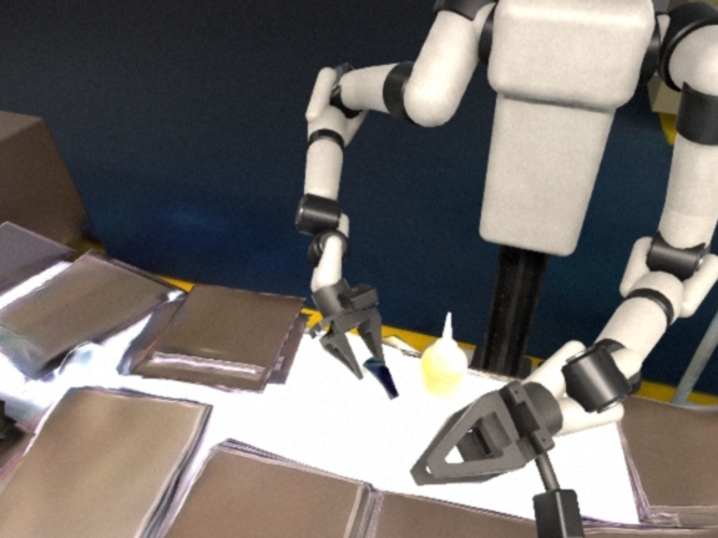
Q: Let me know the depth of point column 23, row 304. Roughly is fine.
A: Looks like 37 inches.
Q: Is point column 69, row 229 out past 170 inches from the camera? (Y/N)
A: N.
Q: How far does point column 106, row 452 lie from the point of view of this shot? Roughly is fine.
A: Approximately 28 inches.
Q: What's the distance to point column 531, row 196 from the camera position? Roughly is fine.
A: Close to 32 inches.
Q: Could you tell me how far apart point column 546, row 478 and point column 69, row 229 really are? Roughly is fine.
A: 67 inches or so.
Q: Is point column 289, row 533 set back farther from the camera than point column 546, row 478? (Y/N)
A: Y.
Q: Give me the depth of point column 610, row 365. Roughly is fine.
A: Maybe 19 inches.
